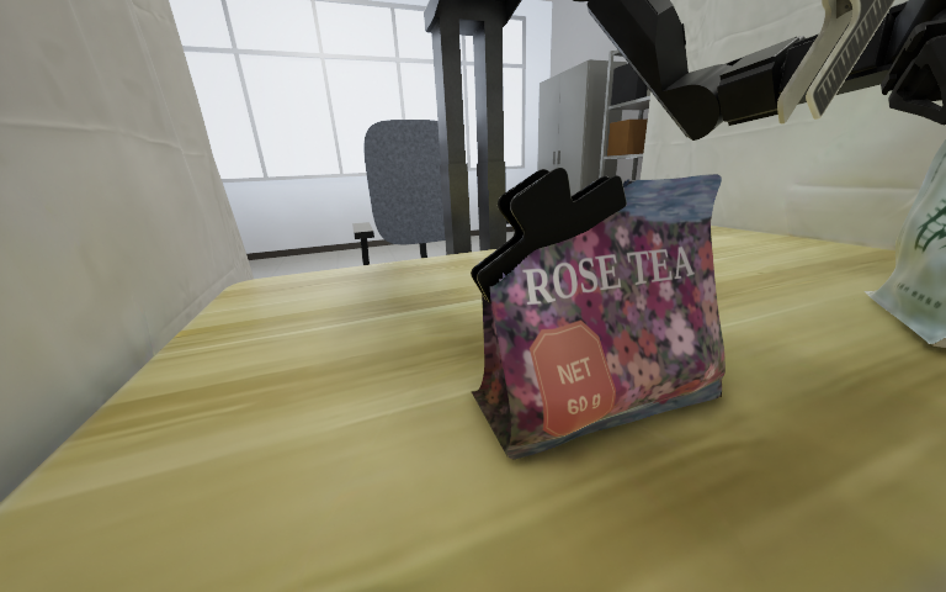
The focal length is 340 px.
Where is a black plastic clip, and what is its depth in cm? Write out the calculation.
Location: (542, 225)
Opposite edges: (514, 185), (556, 242)
Apparent span = sqrt((556 - 514)**2 + (242 - 185)**2) = 71 px
Physical span ~ 3.8 cm
Distance = focal length * physical span / apparent span = 340 * 3.8 / 71 = 18.2 cm
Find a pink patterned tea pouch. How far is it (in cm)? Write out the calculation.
Location: (625, 306)
Opposite edges: (581, 234), (637, 420)
Apparent span = sqrt((637 - 581)**2 + (420 - 234)**2) = 194 px
Physical span ~ 12.0 cm
Distance = focal length * physical span / apparent span = 340 * 12.0 / 194 = 21.0 cm
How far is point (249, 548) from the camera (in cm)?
15.0
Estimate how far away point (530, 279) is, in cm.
17.7
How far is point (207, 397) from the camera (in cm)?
25.5
